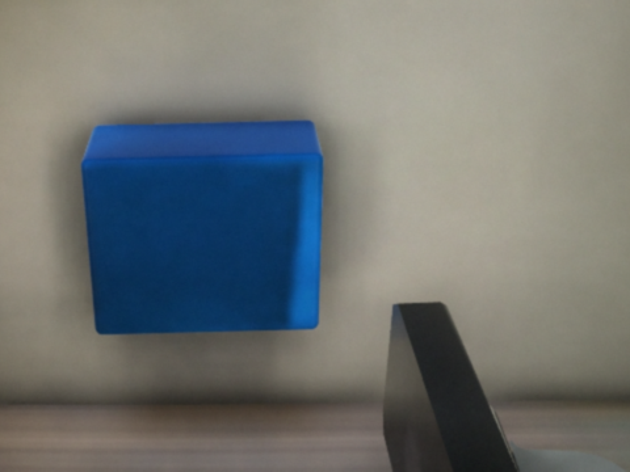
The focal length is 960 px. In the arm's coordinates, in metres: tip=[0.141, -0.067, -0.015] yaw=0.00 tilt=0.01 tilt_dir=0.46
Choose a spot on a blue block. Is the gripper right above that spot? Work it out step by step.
Blue block: pixel (206, 198)
Going straight down, the gripper lands at: (185, 294)
Error right in the picture ≈ 0.003 m
Error up in the picture ≈ 0.016 m
Picture right, in the arm's axes = (cos(yaw), sin(yaw)) = (cos(0.00), sin(0.00)) = (1.000, 0.000)
Picture up, in the arm's axes = (-sin(yaw), cos(yaw)) = (0.000, 1.000)
Move = error right × picture right + error up × picture up = 0.003 × (1.000, 0.000) + 0.016 × (0.000, 1.000) = (0.003, 0.016) m
New position = tip + move = (0.141, -0.067) + (0.003, 0.016) = (0.144, -0.051) m
Length of the move = √(0.003² + 0.016²) = 0.016 m
Lined up (within 0.02 m)? 0.016 < 0.02, so yes
